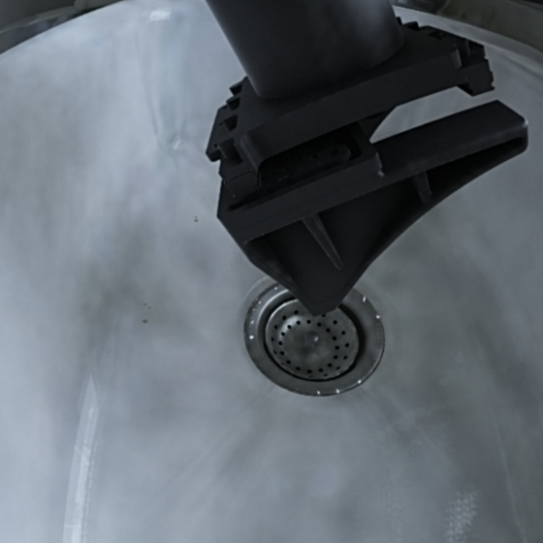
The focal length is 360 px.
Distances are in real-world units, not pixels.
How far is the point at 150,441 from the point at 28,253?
0.453 feet

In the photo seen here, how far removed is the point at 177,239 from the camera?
327mm

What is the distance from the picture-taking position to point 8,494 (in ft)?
0.412

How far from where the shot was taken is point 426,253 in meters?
0.327

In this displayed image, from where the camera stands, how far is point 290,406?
23.4 cm

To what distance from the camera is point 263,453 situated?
20.9cm

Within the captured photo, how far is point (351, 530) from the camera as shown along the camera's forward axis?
0.172m

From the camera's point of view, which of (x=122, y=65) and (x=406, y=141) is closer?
(x=406, y=141)

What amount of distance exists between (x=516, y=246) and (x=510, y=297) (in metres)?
0.043

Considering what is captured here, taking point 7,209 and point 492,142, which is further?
point 7,209

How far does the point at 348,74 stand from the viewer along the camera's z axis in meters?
0.091

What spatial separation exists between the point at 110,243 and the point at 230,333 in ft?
0.409

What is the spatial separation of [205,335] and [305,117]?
0.205 metres

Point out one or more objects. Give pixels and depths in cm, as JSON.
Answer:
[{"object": "sink drain strainer", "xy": [289, 330], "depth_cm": 31.4}]

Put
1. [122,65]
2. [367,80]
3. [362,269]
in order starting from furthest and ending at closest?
[122,65] > [362,269] > [367,80]

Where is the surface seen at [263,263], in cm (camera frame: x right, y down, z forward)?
(-0.3, -0.3, 12.0)

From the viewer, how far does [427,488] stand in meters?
0.188

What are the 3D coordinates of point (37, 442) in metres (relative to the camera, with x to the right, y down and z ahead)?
(-0.138, 0.099, 0.162)
